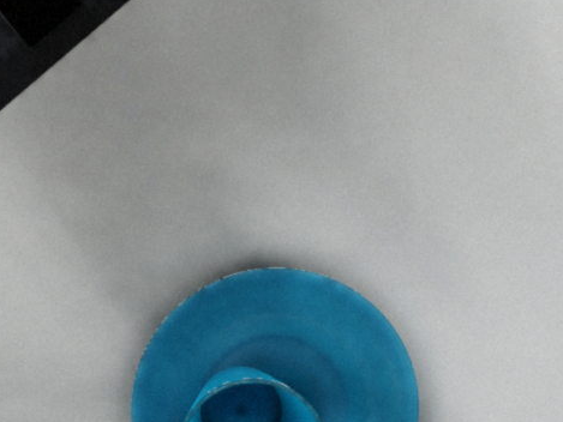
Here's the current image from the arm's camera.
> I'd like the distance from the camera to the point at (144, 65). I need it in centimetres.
23.5
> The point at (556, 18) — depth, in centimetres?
25.3
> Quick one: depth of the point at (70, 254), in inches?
9.0
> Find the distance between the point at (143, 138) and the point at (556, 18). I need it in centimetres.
14.7
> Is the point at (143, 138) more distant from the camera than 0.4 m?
No
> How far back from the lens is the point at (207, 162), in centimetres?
23.5
